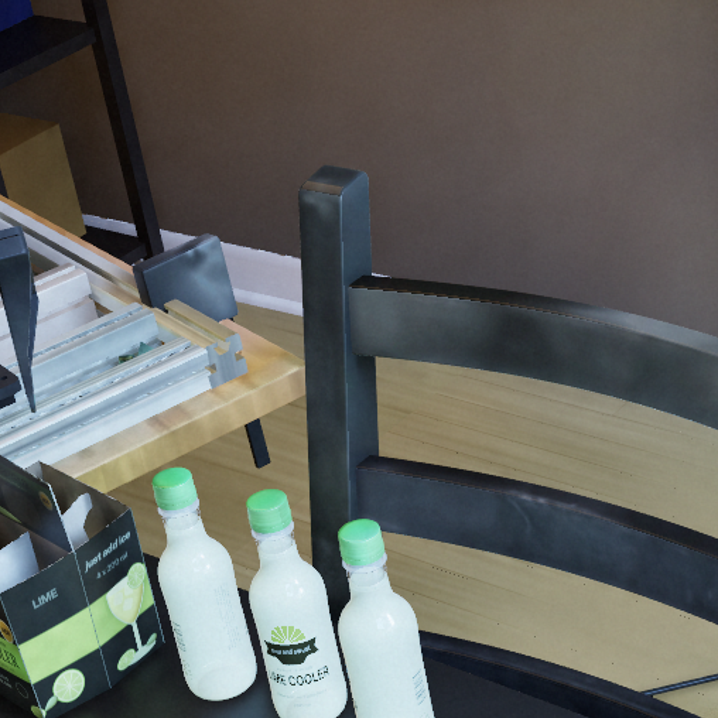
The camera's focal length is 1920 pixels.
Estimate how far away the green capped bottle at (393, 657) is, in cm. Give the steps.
Actual size ≈ 4.6 cm
Endpoints: (346, 666), (421, 653)
Size in the image = sqrt((421 - 346)^2 + (666 - 653)^2) = 76 px
Distance from the camera = focal length * actual size / size in the image = 1920 * 4.6 / 76 = 116.2 cm
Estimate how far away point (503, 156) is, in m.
2.928
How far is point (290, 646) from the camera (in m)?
1.195
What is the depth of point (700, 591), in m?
1.183
